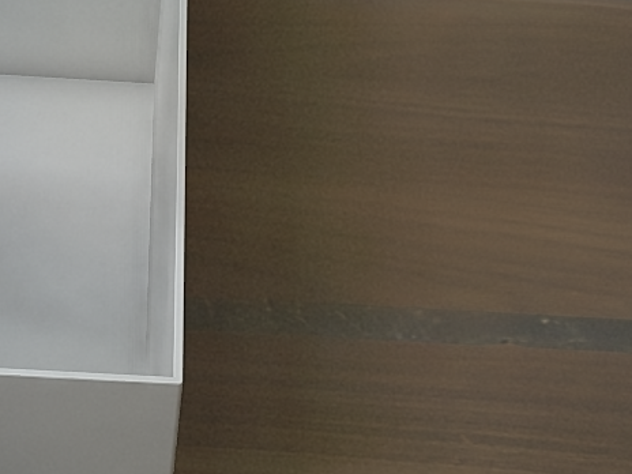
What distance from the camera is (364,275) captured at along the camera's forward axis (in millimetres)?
850

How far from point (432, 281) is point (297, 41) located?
17.5 centimetres

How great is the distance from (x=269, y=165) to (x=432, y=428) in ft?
0.55

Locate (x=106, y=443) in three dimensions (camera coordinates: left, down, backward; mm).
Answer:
(55, 54, -532)

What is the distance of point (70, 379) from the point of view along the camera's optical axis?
515mm

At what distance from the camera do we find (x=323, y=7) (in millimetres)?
996

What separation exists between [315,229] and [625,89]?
193 millimetres

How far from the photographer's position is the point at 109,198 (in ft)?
2.84

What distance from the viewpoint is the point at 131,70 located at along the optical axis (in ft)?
3.03

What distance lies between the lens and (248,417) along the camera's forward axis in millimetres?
781

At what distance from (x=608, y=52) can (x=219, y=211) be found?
236 millimetres

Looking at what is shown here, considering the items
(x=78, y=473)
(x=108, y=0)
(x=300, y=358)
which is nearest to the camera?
(x=78, y=473)

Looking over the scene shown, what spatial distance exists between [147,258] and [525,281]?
16.0 cm

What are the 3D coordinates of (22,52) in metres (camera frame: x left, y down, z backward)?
(0.134, -0.084, -0.914)

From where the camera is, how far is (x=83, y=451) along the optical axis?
53.3 cm

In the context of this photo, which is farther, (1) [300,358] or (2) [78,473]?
(1) [300,358]

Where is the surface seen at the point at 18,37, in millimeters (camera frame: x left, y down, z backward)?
(135, -90, -909)

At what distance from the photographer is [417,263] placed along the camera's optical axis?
33.85 inches

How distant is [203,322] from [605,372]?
164 millimetres

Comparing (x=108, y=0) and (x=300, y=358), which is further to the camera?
(x=108, y=0)

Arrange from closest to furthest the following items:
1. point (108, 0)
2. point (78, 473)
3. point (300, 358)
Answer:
point (78, 473), point (300, 358), point (108, 0)

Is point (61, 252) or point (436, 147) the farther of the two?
point (436, 147)

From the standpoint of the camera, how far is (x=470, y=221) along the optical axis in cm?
88.5
